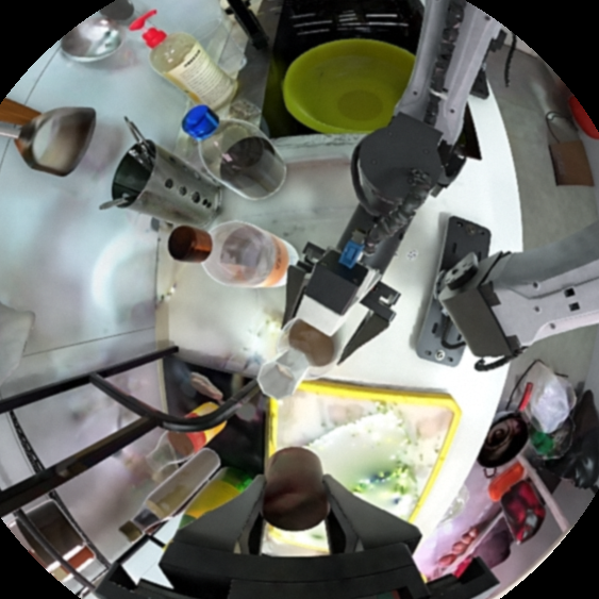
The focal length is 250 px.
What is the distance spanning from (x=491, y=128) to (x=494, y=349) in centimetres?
38.1

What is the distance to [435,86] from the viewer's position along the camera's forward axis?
0.111m

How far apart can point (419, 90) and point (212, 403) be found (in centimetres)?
48.2

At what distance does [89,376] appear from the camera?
23.2cm

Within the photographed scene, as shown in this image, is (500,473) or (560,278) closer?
(560,278)

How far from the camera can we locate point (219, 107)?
0.377m

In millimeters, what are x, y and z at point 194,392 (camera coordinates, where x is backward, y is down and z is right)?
(-384, 162, -185)

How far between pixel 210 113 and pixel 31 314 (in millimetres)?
269

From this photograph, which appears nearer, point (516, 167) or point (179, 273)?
point (179, 273)

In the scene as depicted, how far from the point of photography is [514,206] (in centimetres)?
25.9

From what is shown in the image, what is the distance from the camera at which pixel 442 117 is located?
0.459 feet

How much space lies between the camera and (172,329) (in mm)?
427

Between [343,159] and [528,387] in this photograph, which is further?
[528,387]

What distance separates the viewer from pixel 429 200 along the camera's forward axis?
11.77 inches

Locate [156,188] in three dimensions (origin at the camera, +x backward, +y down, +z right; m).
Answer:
(-0.249, -0.141, -0.176)

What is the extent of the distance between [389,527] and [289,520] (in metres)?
0.060

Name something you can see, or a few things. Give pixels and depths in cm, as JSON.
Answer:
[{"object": "bottle", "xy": [258, 262], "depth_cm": 22.3}, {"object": "metal spatula", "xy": [65, 155], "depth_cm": 15.7}]

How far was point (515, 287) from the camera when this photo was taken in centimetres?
12.0
